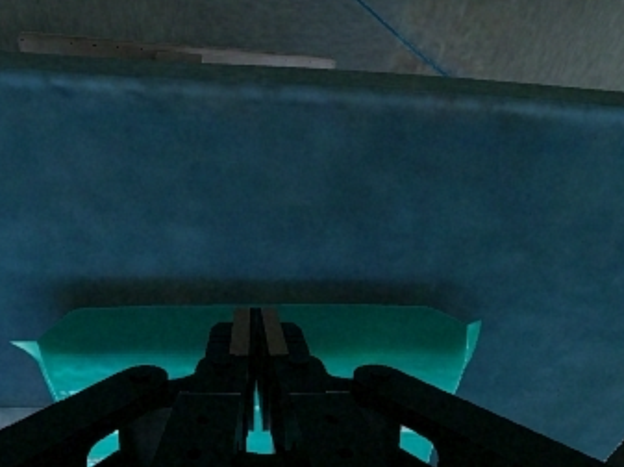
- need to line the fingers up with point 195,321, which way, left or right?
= left
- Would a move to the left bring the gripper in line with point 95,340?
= yep
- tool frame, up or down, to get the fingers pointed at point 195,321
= down
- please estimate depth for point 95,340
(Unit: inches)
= 7.6
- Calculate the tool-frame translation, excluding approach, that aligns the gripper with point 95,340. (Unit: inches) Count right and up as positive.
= (-2.5, -0.6)
